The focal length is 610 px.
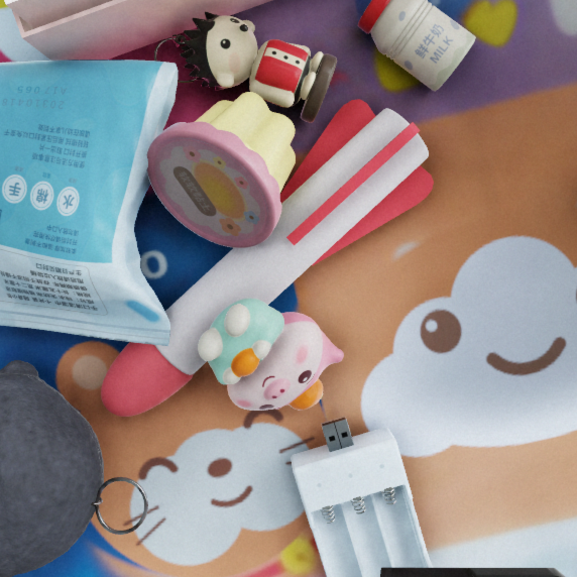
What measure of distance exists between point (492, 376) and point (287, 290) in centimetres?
10.5

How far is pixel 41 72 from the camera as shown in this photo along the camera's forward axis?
24.0 centimetres

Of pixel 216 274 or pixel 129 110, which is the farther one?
pixel 216 274

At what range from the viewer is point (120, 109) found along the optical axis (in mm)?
233

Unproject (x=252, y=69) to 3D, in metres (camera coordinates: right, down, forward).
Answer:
(-0.015, -0.090, 0.251)

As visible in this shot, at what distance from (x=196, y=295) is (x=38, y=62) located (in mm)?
115

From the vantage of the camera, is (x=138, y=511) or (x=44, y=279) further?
(x=138, y=511)

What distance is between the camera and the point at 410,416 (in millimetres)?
293

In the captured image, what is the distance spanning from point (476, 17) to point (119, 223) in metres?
0.179

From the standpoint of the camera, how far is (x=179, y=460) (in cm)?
29.1

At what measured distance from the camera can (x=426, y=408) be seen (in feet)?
0.959

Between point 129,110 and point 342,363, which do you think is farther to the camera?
point 342,363

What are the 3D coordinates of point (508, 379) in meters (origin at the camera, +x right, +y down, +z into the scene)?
(0.103, 0.043, 0.291)

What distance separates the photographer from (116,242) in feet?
0.785

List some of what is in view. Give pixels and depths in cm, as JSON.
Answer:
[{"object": "white usb charger", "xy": [365, 485], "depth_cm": 27.2}, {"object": "small white bottle", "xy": [417, 30], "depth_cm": 24.8}]

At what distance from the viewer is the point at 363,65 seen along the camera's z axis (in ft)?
0.898

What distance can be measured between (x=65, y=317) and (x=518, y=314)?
0.672 feet

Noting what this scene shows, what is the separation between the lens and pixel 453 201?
11.09 inches
